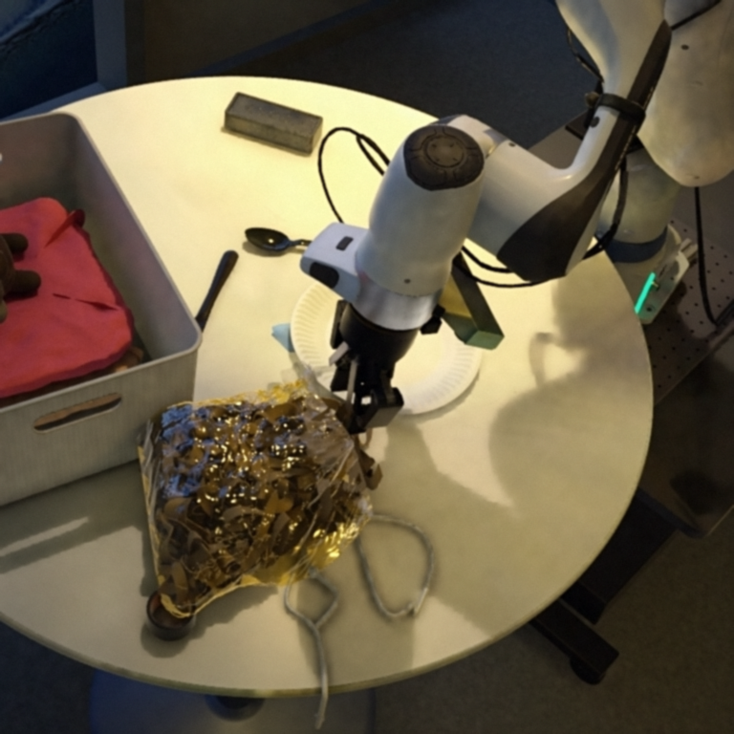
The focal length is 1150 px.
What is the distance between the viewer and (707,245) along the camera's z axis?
5.975 ft

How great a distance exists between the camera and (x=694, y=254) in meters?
1.777

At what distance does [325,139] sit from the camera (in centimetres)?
114.9

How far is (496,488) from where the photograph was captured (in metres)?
1.242

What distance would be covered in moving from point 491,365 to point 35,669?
4.157ft

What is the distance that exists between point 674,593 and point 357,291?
5.456 ft

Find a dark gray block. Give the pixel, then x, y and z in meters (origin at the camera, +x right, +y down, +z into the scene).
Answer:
(295, 138), at (-0.094, -0.303, 1.527)

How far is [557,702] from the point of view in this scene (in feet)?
7.449

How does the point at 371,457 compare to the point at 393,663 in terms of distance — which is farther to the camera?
the point at 371,457

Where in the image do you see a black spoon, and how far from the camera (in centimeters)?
(269,243), 142.9 centimeters

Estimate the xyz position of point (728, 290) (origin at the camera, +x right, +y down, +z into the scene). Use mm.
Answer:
(552, -117, 1761)

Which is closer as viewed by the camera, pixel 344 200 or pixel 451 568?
pixel 451 568

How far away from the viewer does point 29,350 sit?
1177mm

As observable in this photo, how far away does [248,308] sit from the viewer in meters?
1.360

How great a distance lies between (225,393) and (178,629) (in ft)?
0.981

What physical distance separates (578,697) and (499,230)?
1.510 metres

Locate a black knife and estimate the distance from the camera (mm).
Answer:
(219, 280), 1375 mm

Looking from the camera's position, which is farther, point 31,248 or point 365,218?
point 365,218

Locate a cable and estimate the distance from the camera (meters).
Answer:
[318, 715], 1.100 meters

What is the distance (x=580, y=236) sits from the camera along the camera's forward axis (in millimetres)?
1012

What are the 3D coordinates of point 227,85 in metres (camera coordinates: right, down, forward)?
(-0.195, -0.394, 1.616)
